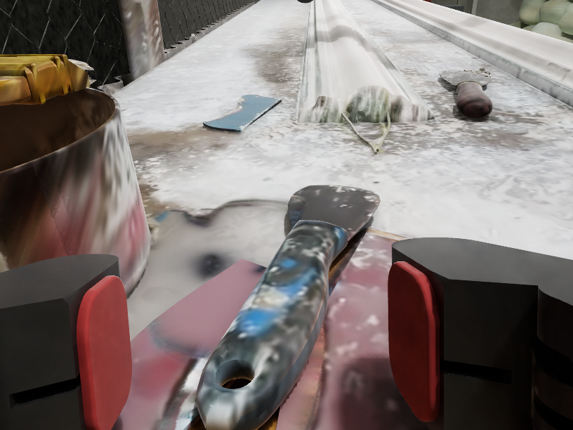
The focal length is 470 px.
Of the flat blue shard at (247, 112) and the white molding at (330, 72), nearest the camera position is the flat blue shard.
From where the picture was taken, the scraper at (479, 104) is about 42.6 centimeters away.
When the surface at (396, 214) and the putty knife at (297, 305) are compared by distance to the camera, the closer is the putty knife at (297, 305).
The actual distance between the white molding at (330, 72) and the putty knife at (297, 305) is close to 42.5 centimeters.
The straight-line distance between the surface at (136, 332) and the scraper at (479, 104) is 36.0 centimeters.
